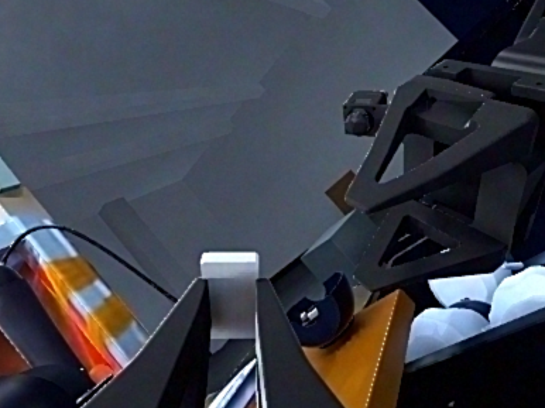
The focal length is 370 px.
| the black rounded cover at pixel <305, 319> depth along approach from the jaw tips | 0.214 m |
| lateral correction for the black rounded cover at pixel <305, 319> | right |
